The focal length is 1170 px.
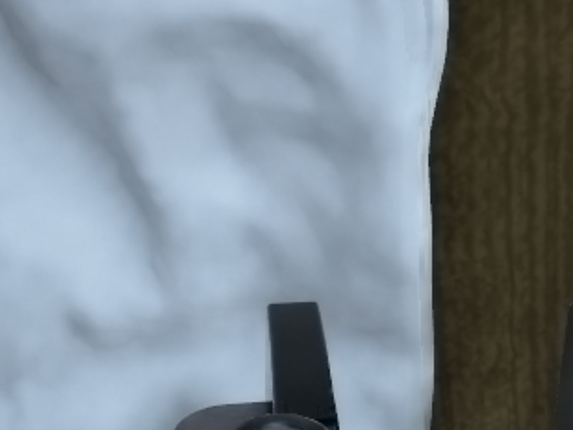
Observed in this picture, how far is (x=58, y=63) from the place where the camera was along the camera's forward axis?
0.609 feet

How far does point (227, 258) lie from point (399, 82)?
4.2cm

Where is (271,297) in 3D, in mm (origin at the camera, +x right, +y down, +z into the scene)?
(-3, 14, 203)

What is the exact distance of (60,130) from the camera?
0.195 metres

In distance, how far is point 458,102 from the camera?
7.74 inches

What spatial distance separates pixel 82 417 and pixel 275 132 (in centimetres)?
6.2

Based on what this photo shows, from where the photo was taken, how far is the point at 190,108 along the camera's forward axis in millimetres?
191

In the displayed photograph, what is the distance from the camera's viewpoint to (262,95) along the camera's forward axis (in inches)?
7.44

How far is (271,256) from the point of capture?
200 millimetres

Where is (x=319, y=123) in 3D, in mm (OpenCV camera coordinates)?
(5, -14, 188)

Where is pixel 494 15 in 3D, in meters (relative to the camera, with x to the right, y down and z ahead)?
(0.033, -0.031, 0.191)

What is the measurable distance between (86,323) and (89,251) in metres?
0.013

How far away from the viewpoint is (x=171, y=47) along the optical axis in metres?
0.185

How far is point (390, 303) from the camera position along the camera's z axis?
0.645 feet

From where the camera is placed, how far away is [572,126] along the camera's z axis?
0.201m
